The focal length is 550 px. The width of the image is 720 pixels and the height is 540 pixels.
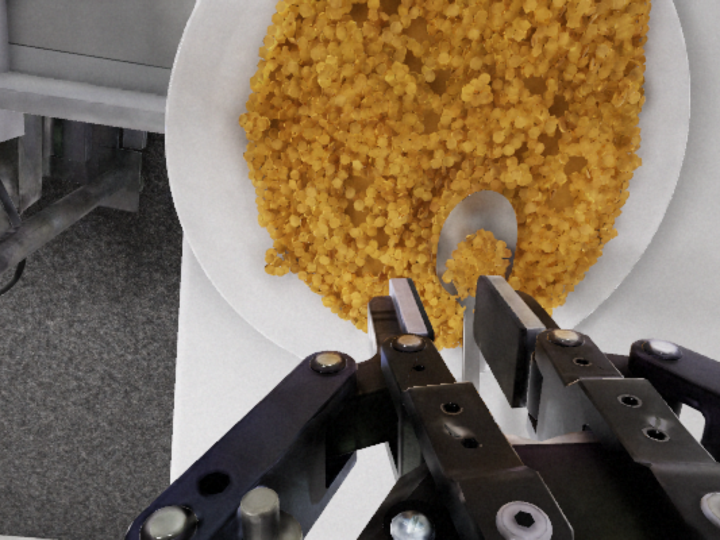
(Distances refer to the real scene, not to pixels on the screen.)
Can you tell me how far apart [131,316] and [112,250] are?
15.8cm

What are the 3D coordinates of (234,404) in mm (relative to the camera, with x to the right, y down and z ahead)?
(-59, 63, 257)

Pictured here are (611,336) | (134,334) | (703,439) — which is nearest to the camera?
(703,439)

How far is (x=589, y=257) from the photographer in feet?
0.74

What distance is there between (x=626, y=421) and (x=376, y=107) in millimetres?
138

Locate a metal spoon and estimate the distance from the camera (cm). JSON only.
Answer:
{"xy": [484, 205], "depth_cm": 21.2}

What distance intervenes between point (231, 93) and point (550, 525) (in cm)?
17.4

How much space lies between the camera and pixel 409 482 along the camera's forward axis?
89 millimetres

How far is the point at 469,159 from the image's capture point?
0.21m

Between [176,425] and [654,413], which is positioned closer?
[654,413]

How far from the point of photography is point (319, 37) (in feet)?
0.63

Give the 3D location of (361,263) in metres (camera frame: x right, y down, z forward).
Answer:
(0.000, -0.002, 0.218)

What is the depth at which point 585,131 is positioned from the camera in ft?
0.67

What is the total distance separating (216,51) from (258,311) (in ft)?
0.32

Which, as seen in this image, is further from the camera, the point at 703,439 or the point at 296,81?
the point at 296,81

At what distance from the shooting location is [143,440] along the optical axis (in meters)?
1.34

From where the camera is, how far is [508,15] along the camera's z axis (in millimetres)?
185

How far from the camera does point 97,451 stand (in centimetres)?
133.8
